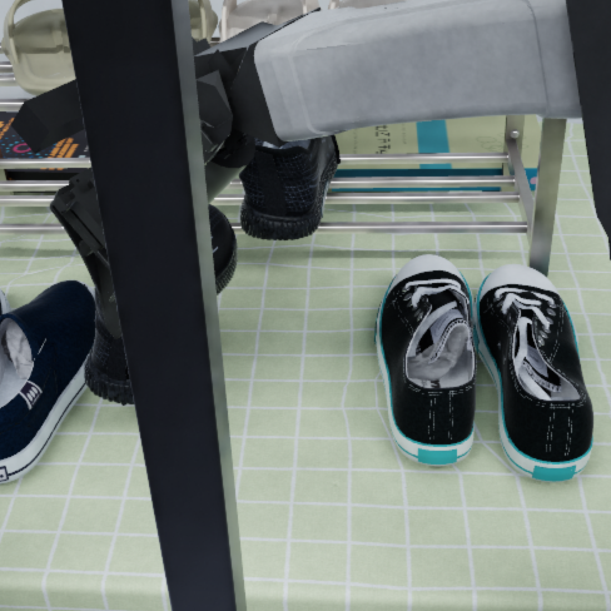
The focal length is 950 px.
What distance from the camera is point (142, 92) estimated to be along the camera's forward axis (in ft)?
0.892

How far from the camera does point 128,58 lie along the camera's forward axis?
266 millimetres

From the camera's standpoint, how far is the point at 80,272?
106.0cm

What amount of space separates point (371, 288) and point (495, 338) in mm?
186

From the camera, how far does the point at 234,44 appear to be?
0.543 m

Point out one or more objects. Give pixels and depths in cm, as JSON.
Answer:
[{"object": "dark blue slip-on shoe", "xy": [39, 374], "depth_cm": 82.9}, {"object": "black canvas shoe", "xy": [522, 362], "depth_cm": 83.1}]

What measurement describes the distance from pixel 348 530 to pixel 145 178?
1.715 feet

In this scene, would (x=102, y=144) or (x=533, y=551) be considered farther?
(x=533, y=551)

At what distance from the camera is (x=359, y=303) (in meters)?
1.008

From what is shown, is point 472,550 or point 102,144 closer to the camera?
point 102,144

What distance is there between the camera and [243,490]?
792 millimetres

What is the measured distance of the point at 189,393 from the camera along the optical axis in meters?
0.338

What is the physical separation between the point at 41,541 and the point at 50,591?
4.7 cm

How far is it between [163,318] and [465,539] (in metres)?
0.496

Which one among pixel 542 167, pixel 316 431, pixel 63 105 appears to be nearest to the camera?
pixel 63 105

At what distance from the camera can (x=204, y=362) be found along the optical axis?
330 millimetres

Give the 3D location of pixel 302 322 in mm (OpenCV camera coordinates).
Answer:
(-3, 18, 983)

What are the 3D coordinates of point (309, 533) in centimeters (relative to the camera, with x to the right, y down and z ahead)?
(0.4, 18.4, 75.2)
